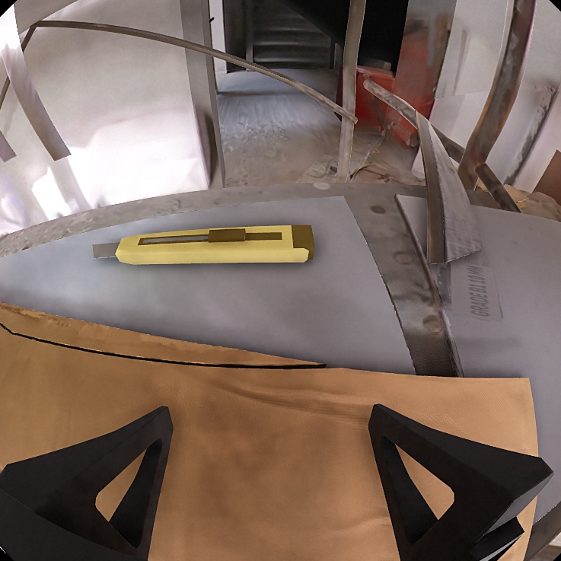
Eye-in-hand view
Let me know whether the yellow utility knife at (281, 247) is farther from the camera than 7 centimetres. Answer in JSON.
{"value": true}

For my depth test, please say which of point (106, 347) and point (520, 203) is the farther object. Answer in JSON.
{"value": "point (520, 203)"}

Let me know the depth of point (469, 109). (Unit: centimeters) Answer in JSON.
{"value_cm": 80.7}

